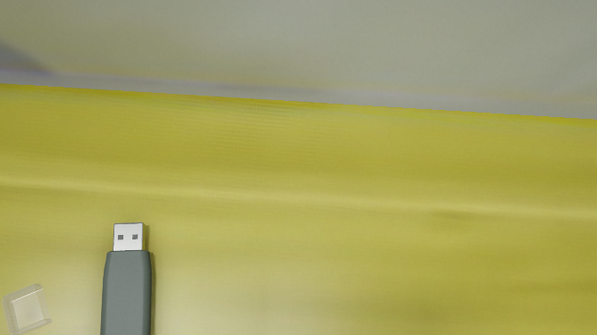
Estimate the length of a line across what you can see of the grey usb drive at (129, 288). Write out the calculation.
Actual size ≈ 1.9 cm
Opposite edges: (102, 288), (151, 289)
Apparent size = √((151 - 102)² + (289 - 288)²) = 49 px
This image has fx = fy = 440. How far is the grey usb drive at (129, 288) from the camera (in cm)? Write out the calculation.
Depth = focal length · actual size / apparent size = 440 · 1.9 / 49 = 17.1 cm
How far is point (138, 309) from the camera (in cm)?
16.8
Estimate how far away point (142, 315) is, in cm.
16.7
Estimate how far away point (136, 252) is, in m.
0.174
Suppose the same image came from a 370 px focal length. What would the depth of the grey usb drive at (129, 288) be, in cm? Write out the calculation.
Depth = focal length · actual size / apparent size = 370 · 1.9 / 49 = 14.3 cm
